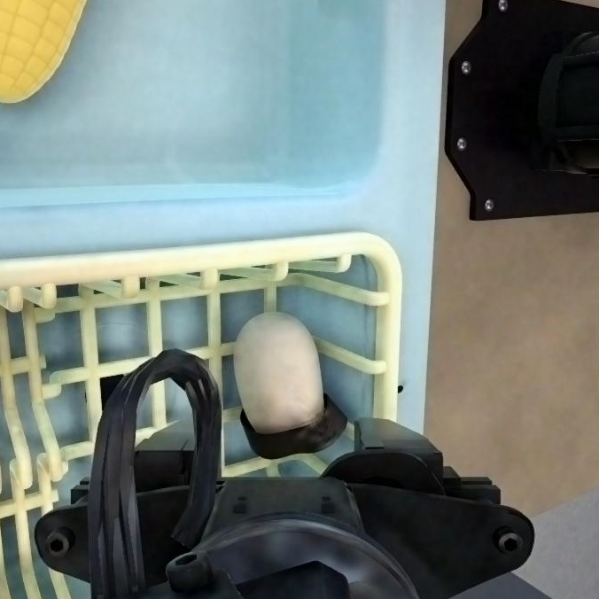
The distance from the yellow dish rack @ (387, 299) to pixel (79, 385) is 119mm.
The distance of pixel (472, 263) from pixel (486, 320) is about 51mm.
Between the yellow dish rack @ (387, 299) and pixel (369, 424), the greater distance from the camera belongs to the yellow dish rack @ (387, 299).
